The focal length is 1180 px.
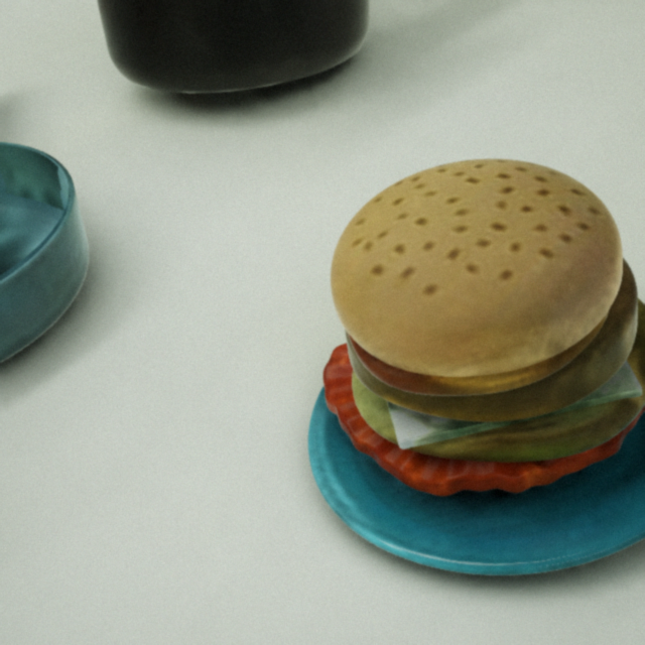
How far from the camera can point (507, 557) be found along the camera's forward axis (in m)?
0.257

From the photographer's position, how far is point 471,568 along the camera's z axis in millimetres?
257

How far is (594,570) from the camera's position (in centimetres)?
26.1

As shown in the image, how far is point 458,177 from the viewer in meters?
0.273

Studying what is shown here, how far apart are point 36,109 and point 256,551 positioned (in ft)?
0.910

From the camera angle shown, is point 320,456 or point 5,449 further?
point 5,449

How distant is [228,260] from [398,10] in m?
0.192

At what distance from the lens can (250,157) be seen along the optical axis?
0.434 m

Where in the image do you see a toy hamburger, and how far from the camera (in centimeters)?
(459,257), 25.1 centimeters

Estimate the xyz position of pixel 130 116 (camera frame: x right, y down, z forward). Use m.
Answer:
(-0.077, -0.083, 0.476)

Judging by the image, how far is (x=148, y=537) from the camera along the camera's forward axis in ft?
0.949

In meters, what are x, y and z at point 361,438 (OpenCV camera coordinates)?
(0.009, 0.028, 0.283)

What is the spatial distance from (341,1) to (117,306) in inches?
6.14

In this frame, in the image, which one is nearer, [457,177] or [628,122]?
[457,177]

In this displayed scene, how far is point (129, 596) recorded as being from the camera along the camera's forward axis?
0.903 ft

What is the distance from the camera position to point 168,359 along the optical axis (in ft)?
1.132

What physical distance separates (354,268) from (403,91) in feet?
0.698

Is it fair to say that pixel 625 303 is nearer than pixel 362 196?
Yes
